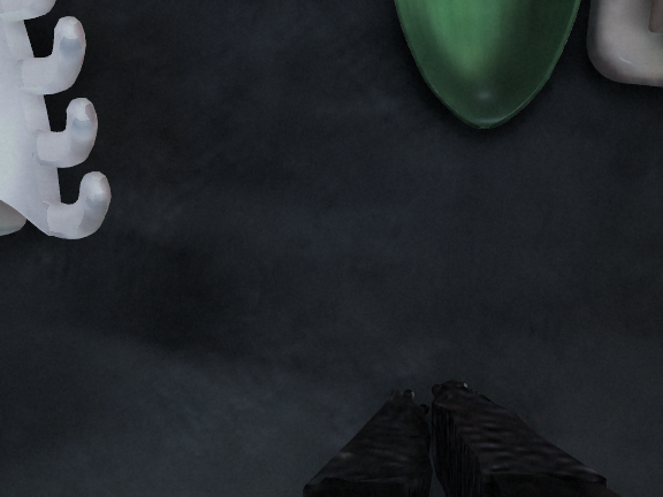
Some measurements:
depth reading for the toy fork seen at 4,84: 81 mm
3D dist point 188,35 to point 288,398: 70 mm
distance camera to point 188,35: 154 mm
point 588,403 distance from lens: 154 mm
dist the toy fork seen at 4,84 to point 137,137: 75 mm
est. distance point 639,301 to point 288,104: 74 mm
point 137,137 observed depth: 156 mm
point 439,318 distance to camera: 155 mm
